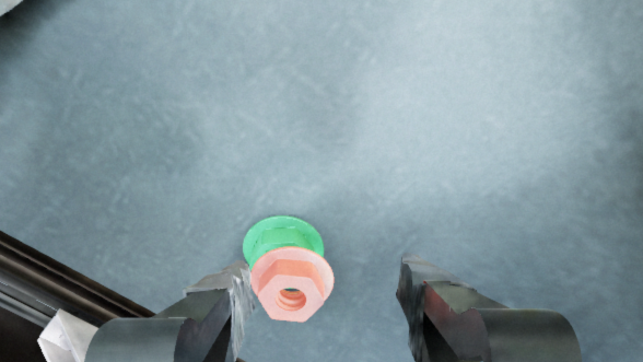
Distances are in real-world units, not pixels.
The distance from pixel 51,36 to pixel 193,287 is 113 millimeters.
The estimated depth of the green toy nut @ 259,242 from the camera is 266 millimeters.
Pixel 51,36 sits 231 millimeters from the camera.
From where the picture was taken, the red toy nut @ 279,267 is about 256 millimeters away.
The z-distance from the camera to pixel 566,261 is 280 millimeters.
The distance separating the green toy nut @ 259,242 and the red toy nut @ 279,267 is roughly 16 millimeters.
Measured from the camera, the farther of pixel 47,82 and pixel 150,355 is pixel 47,82.
